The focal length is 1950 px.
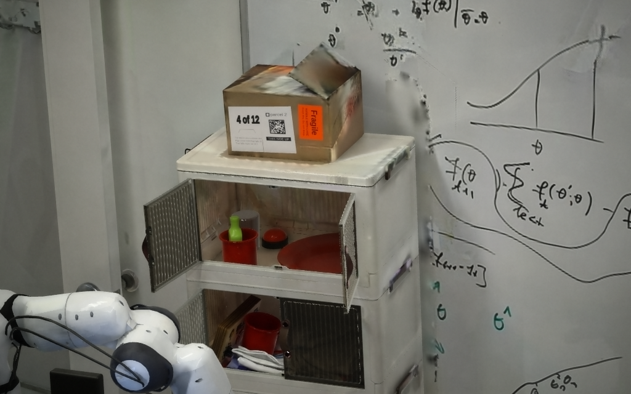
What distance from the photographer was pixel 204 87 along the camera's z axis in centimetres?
486.8

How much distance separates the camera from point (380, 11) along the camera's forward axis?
4464 millimetres

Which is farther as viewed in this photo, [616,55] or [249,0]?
[249,0]

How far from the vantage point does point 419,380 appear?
4.629 meters

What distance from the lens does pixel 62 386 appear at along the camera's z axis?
11.421 ft

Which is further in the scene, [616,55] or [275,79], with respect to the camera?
[275,79]

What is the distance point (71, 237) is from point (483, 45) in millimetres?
1334

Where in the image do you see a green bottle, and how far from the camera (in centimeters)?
(235, 237), 446.6 centimeters

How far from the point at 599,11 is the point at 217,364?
3.651 ft

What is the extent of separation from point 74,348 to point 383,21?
114.0cm

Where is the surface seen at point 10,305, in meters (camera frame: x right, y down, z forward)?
(-0.604, 0.215, 3.864)

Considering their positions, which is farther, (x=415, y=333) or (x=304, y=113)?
(x=415, y=333)

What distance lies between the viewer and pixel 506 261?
4.461m

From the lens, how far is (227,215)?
465.1 centimetres

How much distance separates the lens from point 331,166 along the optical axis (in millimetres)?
4293

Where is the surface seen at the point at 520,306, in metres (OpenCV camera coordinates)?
(0.469, 0.252, 4.475)

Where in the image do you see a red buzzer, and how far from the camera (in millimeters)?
(281, 239), 4615 millimeters

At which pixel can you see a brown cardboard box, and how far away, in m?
(275, 103), 4.314 m

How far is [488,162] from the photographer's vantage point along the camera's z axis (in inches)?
173.59

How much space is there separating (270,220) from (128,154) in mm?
593
